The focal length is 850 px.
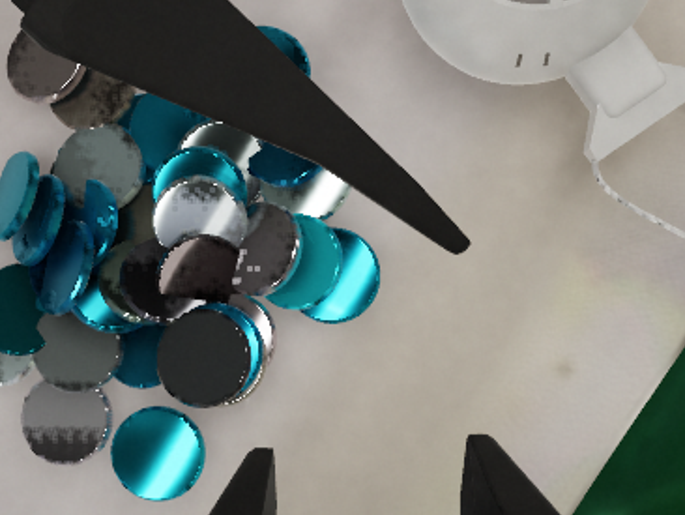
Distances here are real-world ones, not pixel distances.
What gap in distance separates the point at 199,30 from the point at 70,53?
0.055 feet

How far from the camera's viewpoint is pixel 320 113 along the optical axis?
12.4 centimetres

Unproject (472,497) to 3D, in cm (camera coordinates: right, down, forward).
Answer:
(1.7, 3.1, 10.8)

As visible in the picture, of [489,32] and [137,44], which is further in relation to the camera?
[489,32]

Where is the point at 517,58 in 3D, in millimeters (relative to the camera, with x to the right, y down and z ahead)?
(42, -47, 203)

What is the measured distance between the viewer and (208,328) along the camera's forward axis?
0.235 metres

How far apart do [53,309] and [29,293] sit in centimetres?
1.6

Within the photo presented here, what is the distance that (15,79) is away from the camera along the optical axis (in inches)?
9.87

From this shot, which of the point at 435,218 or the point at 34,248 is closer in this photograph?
the point at 435,218

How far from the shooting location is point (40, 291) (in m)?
0.244

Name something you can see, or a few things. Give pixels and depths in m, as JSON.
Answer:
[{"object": "mirror disc", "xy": [154, 450], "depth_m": 0.243}, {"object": "white housing", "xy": [511, 25], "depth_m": 0.194}]

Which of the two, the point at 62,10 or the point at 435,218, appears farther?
the point at 435,218

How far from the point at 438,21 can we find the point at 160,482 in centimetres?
14.8

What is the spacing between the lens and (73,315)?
24.4 centimetres

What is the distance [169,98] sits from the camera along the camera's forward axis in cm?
11.4

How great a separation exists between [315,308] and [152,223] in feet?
0.173

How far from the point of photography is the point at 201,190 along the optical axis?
239 millimetres

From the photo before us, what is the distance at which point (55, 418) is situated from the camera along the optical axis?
0.807ft
